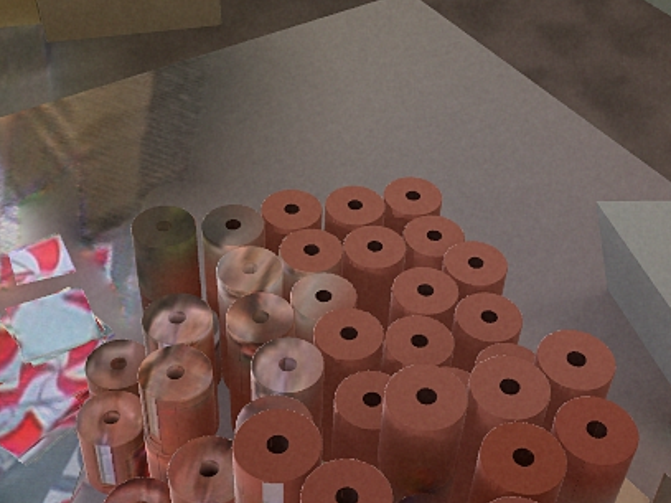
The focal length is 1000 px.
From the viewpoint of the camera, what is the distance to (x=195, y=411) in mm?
1091

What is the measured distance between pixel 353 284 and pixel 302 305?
4.08 inches

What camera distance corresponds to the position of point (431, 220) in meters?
1.287

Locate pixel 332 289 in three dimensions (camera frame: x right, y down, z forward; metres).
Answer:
(-0.004, 0.045, 1.192)

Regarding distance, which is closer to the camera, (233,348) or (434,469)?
(434,469)

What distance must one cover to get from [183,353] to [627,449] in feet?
1.599

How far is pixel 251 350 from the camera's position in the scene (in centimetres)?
113.9

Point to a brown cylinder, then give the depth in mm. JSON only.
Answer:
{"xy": [328, 495], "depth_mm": 853}

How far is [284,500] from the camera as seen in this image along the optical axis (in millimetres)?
882

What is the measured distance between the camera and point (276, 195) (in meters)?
1.311

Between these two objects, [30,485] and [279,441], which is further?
[30,485]

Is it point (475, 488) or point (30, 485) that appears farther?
point (30, 485)

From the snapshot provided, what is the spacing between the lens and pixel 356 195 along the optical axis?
131.7cm

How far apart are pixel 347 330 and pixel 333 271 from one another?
0.383ft

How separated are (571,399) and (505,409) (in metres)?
0.066

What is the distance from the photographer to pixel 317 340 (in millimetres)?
1109

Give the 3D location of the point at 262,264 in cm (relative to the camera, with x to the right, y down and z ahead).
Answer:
(-8.7, 1.6, 121.8)

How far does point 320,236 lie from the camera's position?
1257 millimetres
